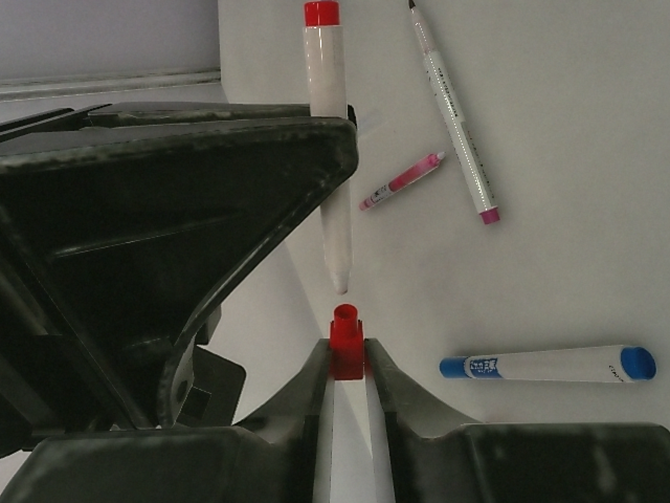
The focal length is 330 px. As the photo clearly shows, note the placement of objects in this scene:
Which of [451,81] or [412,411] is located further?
[451,81]

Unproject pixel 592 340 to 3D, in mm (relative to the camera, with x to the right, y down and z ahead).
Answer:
(128, 44, 161)

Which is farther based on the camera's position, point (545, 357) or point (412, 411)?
point (545, 357)

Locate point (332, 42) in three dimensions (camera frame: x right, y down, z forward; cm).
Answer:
(0.0, -4.7, 7.5)

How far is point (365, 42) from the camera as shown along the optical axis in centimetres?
25.0

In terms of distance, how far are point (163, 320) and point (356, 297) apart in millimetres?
312

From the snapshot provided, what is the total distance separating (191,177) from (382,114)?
20.3cm

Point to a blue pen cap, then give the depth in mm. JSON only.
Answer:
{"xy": [447, 367], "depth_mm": 252}

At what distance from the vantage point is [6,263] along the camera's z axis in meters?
0.082

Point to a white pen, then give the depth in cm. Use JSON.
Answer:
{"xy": [643, 364], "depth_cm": 13.8}

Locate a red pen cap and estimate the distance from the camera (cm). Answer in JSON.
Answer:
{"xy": [340, 344], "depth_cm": 12.8}

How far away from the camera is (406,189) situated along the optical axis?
0.846 ft

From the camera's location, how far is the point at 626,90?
4.76 inches

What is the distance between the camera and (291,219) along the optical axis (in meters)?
0.092

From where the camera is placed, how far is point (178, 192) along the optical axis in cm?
9.1

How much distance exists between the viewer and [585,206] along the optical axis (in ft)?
0.477

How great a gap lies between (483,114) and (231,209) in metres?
0.152

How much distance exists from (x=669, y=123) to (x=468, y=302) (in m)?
0.147

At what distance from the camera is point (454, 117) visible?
0.606 feet

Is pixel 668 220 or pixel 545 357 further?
pixel 545 357
